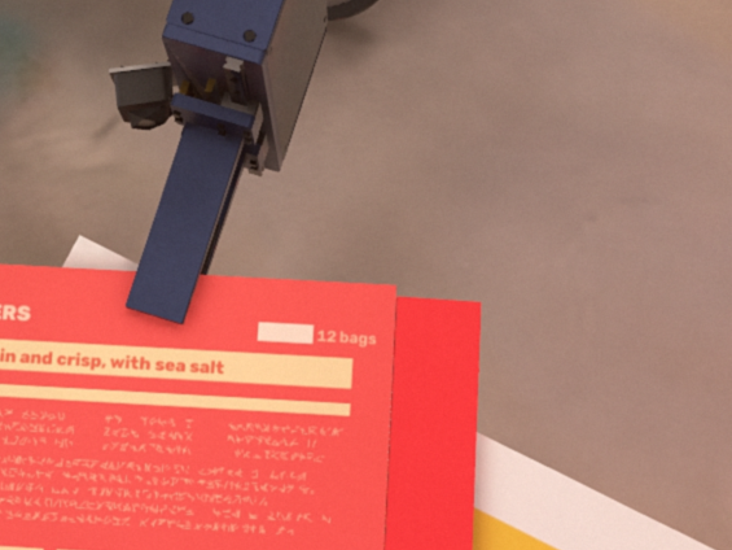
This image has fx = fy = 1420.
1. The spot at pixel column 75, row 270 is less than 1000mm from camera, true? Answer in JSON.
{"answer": true}
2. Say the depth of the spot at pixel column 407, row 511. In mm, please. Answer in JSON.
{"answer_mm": 609}
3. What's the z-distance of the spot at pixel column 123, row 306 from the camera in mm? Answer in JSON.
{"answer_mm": 627}
